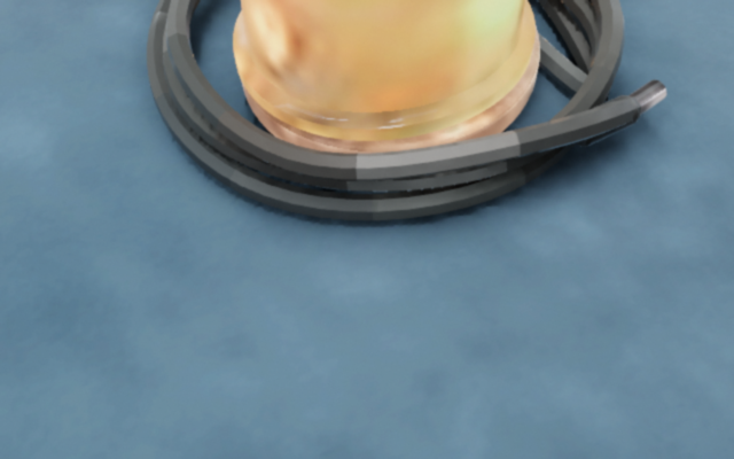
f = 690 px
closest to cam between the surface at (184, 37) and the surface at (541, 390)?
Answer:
That's the surface at (541, 390).
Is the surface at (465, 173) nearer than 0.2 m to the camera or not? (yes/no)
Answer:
yes
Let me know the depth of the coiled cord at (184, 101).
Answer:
The camera is 0.166 m from the coiled cord at (184, 101).
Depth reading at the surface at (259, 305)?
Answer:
Its depth is about 0.143 m.
